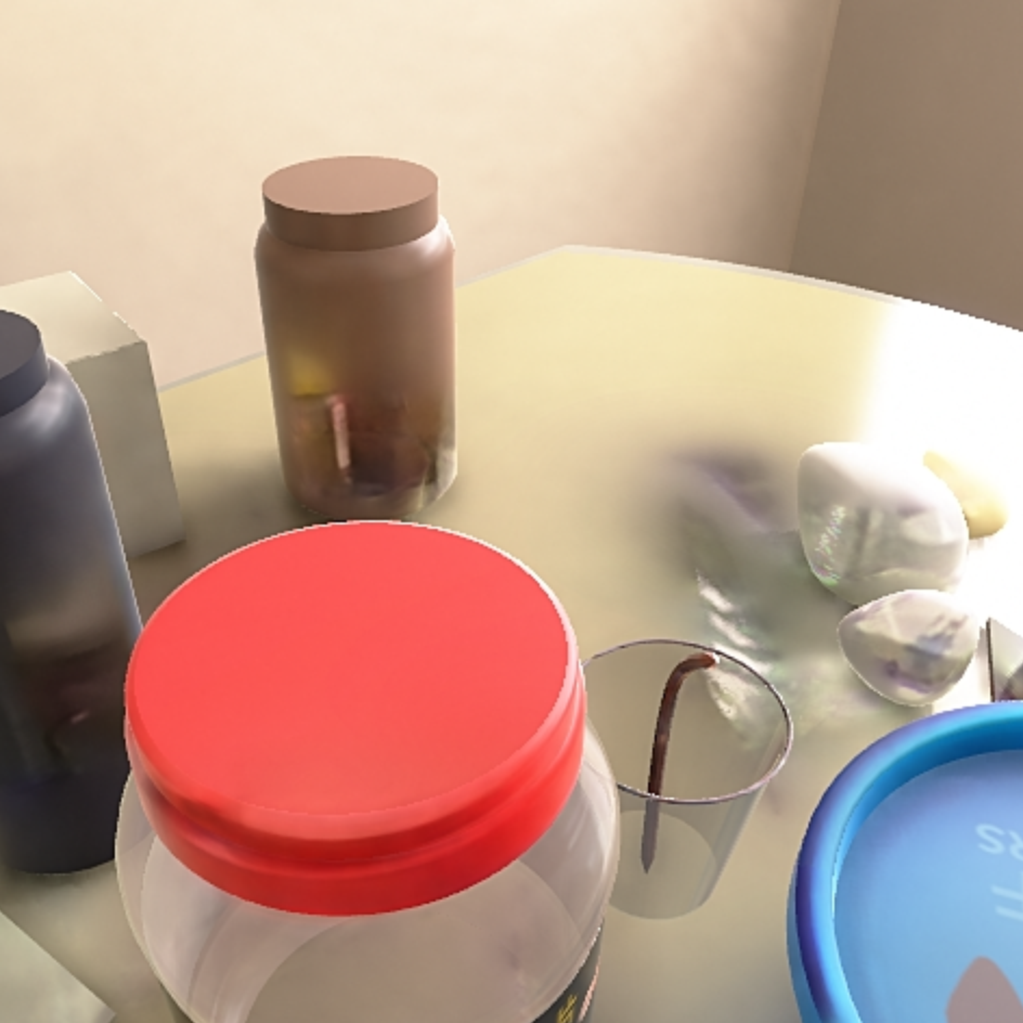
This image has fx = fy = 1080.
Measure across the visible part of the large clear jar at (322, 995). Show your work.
Real span ~ 11.8 cm
Endpoints: (171, 1014), (597, 961)
Span in pixels = sqrt((597 - 171)**2 + (1014 - 961)**2) = 429 px
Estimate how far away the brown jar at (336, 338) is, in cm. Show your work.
Real span ~ 11.0 cm
Endpoints: (264, 340), (455, 337)
Span in pixels = sqrt((455 - 264)**2 + (340 - 337)**2) = 191 px
Depth = focal length * real span / span in pixels = 1080 * 11.0 / 191 = 62.2 cm
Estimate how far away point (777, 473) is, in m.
0.713
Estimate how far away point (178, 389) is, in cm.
81.0
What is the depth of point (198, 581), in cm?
29.8
